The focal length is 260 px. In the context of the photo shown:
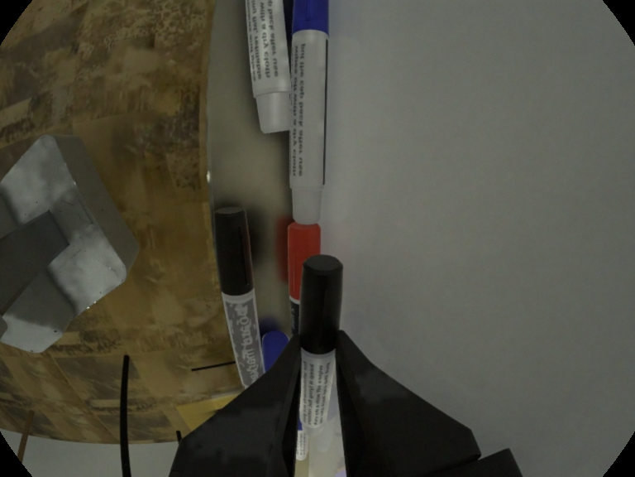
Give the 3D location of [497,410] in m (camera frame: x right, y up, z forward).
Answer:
(0.049, -0.047, 0.047)

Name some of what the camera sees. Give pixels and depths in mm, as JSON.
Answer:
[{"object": "black-capped marker", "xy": [244, 344], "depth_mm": 132}, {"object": "blue-capped marker", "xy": [312, 93], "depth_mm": 103}]

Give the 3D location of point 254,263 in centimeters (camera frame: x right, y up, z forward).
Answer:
(-3.5, -1.4, 13.9)

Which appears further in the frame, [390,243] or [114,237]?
[114,237]

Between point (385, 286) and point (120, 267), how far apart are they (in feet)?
2.507

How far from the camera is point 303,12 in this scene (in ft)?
0.285

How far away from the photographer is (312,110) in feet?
0.347

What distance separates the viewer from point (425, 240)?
7.2 centimetres

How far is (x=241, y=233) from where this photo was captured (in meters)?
0.112

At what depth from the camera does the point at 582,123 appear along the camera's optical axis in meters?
0.026

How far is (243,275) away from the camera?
0.118 metres

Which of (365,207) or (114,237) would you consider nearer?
(365,207)

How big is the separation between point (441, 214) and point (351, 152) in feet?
0.167

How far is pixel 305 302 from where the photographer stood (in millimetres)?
96

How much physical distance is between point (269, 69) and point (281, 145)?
4.0 cm

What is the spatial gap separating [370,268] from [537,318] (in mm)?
66

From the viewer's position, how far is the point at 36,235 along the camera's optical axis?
1.148 feet
